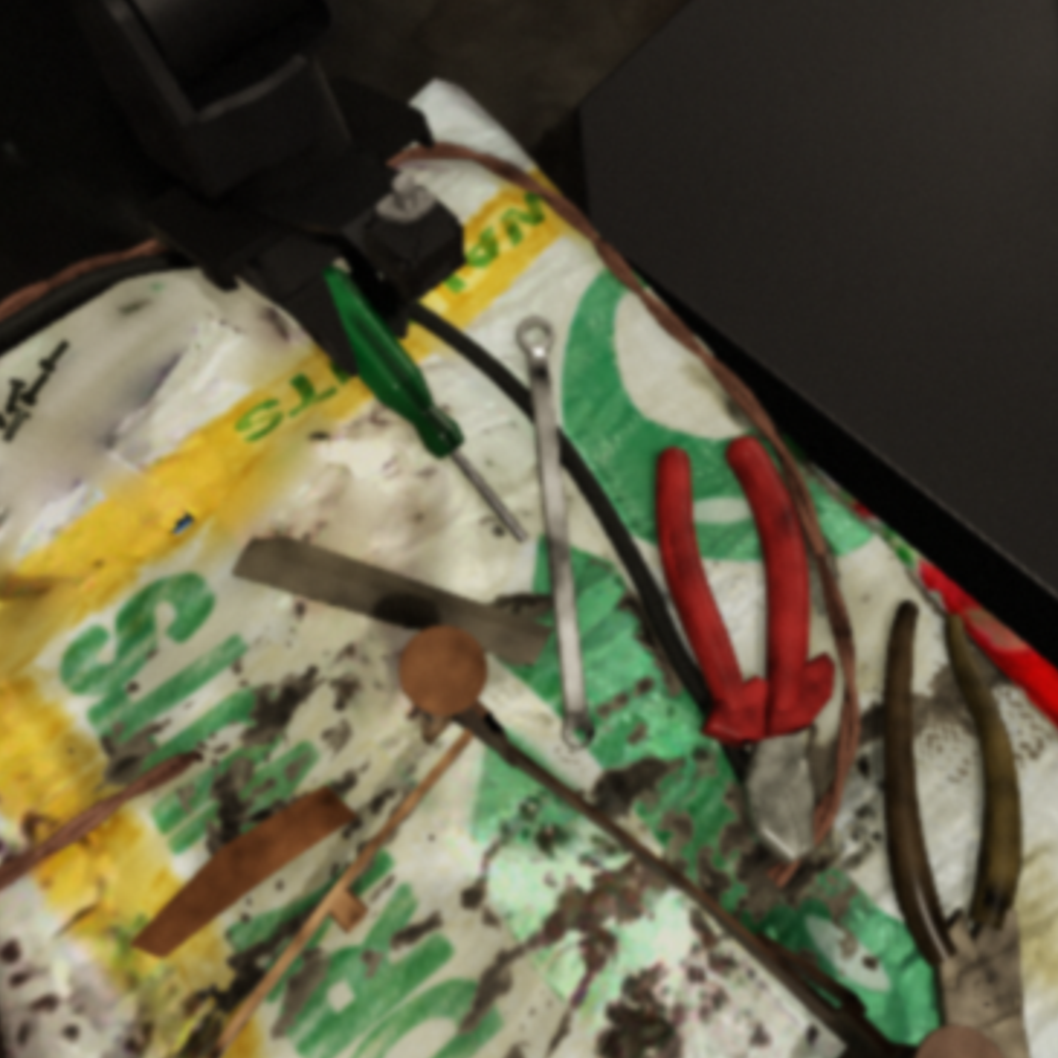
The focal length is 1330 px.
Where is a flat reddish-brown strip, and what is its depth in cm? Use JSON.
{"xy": [192, 905], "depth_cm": 52.5}
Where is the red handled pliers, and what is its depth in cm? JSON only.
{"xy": [775, 763], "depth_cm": 54.4}
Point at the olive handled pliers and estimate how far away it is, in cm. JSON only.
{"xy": [975, 978], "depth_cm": 52.0}
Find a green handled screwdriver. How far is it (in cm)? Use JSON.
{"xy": [410, 389], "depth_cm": 56.5}
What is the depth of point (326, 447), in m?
0.61
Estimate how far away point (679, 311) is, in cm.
78.5
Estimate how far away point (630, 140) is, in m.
0.82
